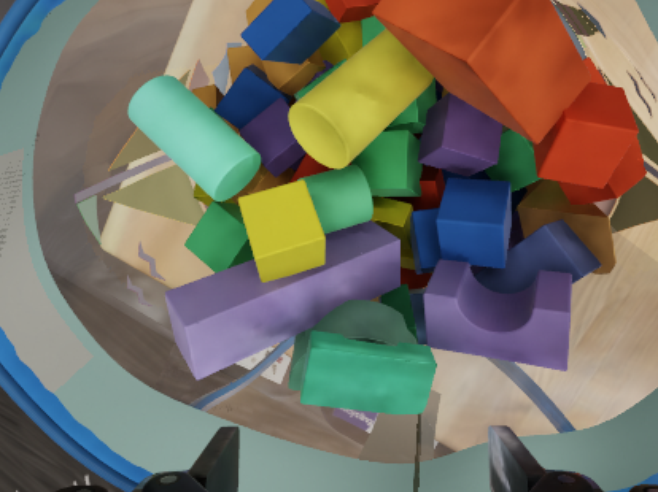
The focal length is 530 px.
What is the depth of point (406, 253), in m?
0.365
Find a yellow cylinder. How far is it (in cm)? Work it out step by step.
Pixel: (359, 89)
Opposite edges: (331, 73), (384, 129)
Apparent span = √((384 − 331)² + (129 − 73)²) = 77 px
True span ≈ 3.9 cm
Depth = focal length × true span / apparent span = 530 × 3.9 / 77 = 26.8 cm
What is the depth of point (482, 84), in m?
0.209
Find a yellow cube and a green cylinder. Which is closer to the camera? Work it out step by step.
Yellow cube: pixel (291, 242), depth ≈ 26.1 cm
Green cylinder: pixel (175, 129), depth ≈ 29.0 cm
Compare the depths: 26.1 < 29.0
Closer: yellow cube
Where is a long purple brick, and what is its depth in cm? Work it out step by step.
Pixel: (361, 264)
Opposite edges: (175, 338), (398, 239)
Apparent span = √((398 − 175)² + (338 − 239)²) = 244 px
True span ≈ 13.5 cm
Depth = focal length × true span / apparent span = 530 × 13.5 / 244 = 29.3 cm
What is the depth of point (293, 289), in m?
0.284
